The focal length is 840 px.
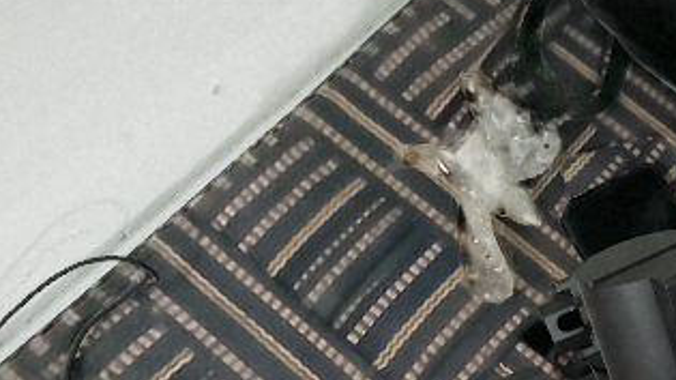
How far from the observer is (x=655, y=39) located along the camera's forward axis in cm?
59.3

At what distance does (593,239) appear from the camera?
1.880ft

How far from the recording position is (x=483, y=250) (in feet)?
1.86

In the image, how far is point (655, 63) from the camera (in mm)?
606

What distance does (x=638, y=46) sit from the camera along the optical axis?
607 millimetres

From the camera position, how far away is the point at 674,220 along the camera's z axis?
1.888 ft

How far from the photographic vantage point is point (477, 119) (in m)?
0.61
